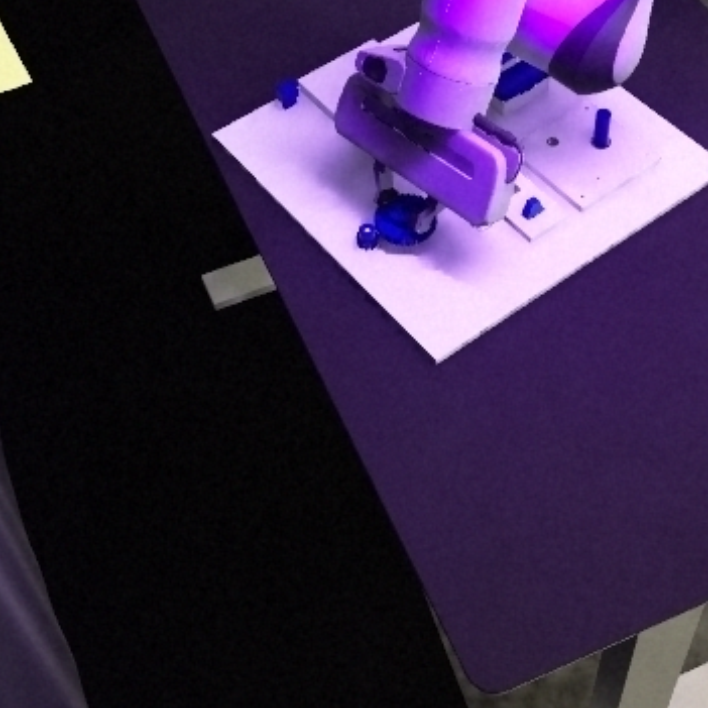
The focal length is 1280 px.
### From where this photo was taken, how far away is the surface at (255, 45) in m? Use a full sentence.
The distance between the lens and the surface at (255, 45) is 1.46m.

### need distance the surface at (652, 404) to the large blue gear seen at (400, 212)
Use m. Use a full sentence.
The vector from the surface at (652, 404) to the large blue gear seen at (400, 212) has a length of 0.30m.

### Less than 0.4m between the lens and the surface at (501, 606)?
no

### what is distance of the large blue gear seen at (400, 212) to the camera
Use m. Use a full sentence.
The large blue gear seen at (400, 212) is at a depth of 1.25m.

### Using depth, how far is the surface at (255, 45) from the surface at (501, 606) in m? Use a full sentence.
Measured in 3D, the distance from the surface at (255, 45) to the surface at (501, 606) is 0.74m.

